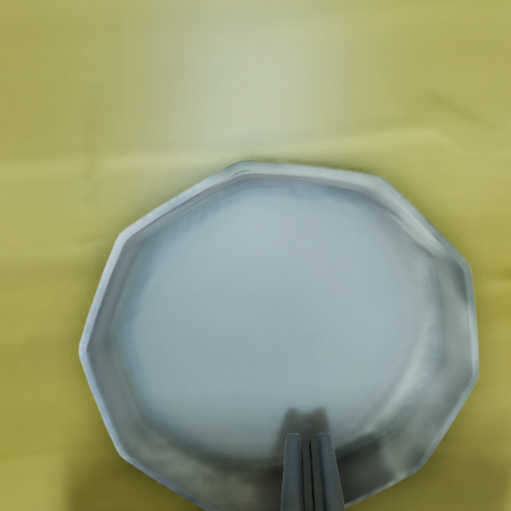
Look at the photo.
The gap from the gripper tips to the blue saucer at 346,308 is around 2.0in.
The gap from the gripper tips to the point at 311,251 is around 2.6in.
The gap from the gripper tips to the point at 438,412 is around 1.7in.
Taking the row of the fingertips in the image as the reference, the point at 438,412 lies above it.
